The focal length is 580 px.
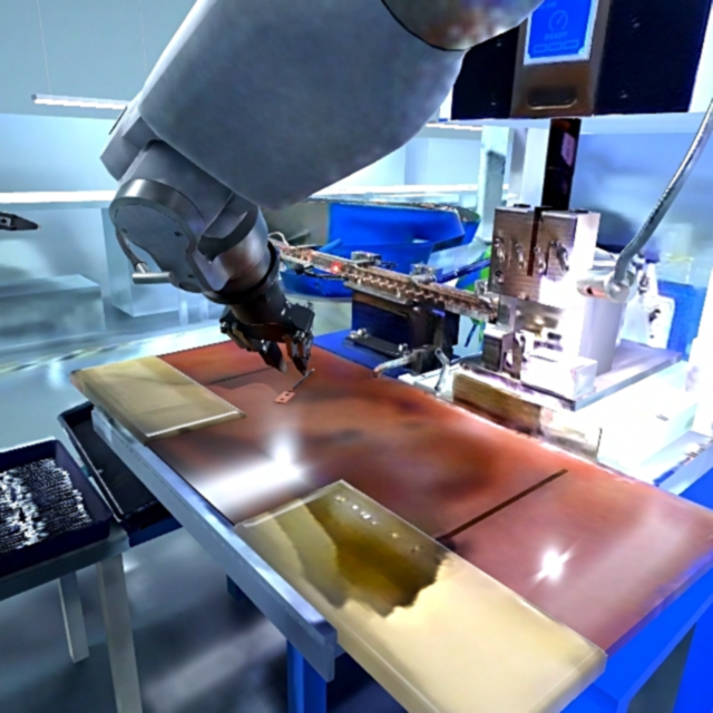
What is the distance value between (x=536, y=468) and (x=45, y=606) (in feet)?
4.349

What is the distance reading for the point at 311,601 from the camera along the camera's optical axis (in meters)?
0.346

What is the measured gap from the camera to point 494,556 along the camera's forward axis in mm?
391

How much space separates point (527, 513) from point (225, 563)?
22.5cm

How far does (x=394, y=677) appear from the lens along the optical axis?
0.971ft

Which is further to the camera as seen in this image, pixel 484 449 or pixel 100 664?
pixel 100 664

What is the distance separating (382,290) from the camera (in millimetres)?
774

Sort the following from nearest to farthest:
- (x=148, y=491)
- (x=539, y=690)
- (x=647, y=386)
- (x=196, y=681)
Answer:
(x=539, y=690), (x=647, y=386), (x=148, y=491), (x=196, y=681)

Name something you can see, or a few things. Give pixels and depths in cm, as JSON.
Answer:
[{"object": "bent grey tube", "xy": [603, 287], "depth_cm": 46.3}, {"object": "feed rail", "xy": [410, 324], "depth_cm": 75.7}, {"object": "crimping machine fixture", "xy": [538, 361], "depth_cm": 55.2}]

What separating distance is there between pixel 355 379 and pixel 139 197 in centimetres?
38.9

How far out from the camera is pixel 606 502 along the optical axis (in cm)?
45.5

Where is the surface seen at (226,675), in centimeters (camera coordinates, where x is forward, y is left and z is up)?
(119.3, 26.6, -65.5)

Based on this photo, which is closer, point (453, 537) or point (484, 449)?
point (453, 537)

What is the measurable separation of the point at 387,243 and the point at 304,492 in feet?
2.067

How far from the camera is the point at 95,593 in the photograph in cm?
140.6

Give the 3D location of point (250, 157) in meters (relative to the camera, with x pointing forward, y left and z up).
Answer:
(0.290, 0.053, 0.099)

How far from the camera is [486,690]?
0.941 ft

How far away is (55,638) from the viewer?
50.09 inches
